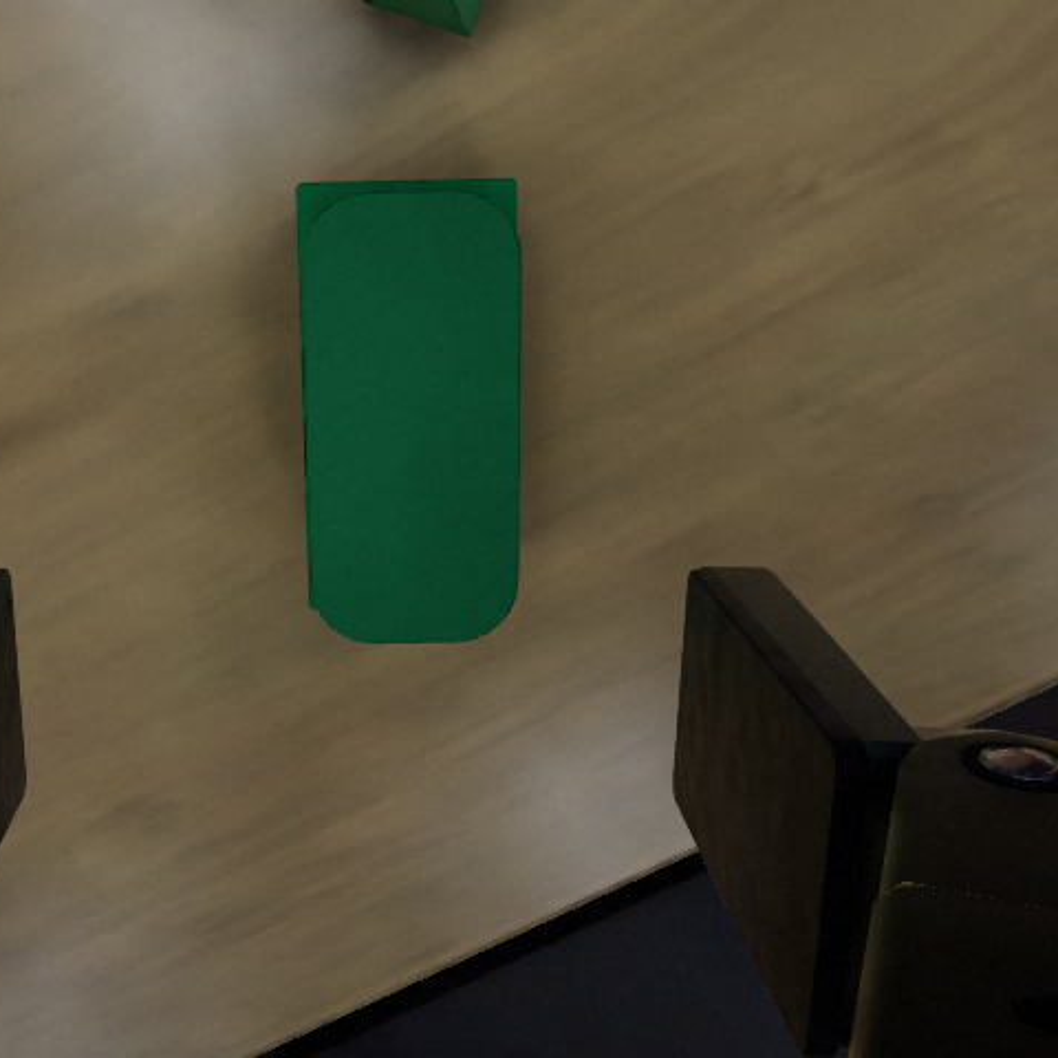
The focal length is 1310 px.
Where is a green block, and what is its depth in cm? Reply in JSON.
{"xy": [450, 287], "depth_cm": 16.7}
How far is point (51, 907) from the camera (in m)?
0.26
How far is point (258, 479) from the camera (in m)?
0.23
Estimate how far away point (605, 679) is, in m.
0.24
